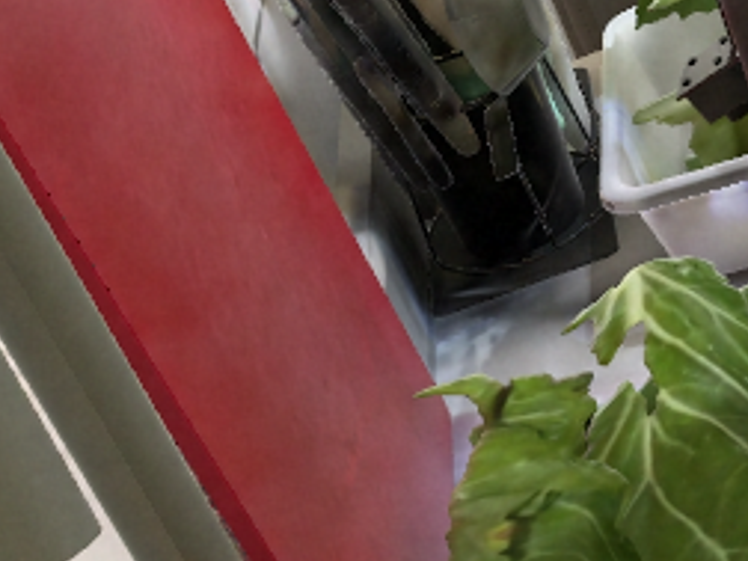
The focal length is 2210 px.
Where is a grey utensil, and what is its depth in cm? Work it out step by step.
Position in the image: (485, 16)
Endpoints: (472, 68), (551, 43)
Size in pixels = sqrt((551 - 472)**2 + (68 - 43)**2) = 83 px
Actual size ~ 4.3 cm
Depth = focal length * actual size / size in pixels = 2210 * 4.3 / 83 = 114.5 cm
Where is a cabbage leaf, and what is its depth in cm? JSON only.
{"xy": [746, 488], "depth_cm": 85.9}
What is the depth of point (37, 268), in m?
0.33
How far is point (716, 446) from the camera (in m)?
0.89
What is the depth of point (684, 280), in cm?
96.0
